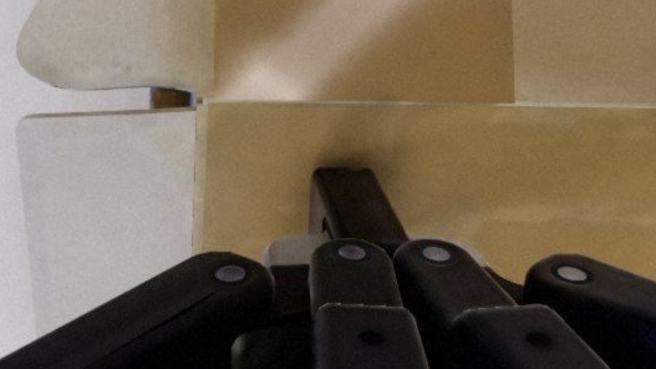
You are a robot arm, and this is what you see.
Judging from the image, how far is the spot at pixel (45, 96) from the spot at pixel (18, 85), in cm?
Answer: 0.8 cm.
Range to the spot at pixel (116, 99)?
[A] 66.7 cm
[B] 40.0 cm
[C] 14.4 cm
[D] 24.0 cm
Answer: [D]
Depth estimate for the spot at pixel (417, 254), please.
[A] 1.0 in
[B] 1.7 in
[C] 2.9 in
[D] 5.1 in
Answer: [D]
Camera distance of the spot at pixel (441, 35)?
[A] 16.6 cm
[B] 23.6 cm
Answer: [A]
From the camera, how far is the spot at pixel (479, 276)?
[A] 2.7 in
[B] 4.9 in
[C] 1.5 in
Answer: [B]
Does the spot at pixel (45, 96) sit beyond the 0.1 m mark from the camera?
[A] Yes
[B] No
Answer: [A]
